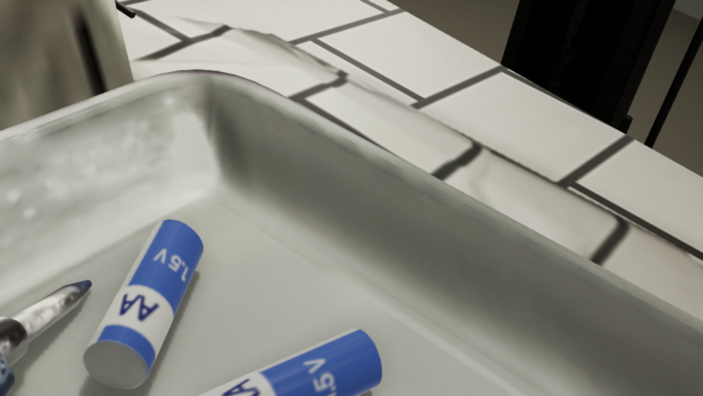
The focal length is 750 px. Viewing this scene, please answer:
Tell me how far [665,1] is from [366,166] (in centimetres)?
59.6

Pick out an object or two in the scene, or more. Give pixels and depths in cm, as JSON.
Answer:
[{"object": "blue screwdriver", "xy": [15, 333], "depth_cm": 16.0}, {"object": "blue battery", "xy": [148, 318], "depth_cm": 16.9}]

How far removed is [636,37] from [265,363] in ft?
2.074

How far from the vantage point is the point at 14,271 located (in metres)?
0.191

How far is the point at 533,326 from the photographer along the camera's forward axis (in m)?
0.188

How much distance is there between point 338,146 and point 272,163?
0.023 m

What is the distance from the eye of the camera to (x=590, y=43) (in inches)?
31.02

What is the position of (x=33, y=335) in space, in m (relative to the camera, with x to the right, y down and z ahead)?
(-0.071, 0.031, 0.168)

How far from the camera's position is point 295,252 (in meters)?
0.215

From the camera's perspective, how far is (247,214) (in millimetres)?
225

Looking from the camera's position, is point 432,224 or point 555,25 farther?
point 555,25

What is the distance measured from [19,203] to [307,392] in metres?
0.090

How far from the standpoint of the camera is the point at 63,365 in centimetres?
17.2

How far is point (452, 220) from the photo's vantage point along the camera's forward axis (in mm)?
198

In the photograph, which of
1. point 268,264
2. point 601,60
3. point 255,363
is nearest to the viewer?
point 255,363

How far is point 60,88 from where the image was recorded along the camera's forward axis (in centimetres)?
23.5

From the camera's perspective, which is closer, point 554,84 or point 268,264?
point 268,264

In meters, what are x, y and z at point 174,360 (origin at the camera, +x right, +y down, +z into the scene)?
(-0.042, 0.038, 0.178)
